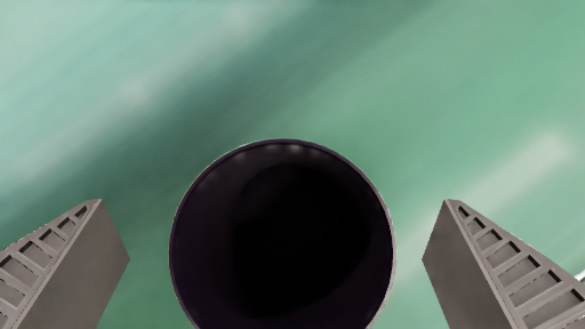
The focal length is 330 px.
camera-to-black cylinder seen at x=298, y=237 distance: 18 cm
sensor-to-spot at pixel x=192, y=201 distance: 9 cm
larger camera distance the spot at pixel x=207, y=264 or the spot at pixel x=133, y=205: the spot at pixel x=133, y=205
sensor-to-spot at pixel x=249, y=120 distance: 19 cm
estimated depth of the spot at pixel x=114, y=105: 19 cm
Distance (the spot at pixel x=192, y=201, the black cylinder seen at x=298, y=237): 9 cm
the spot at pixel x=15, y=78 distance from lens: 19 cm
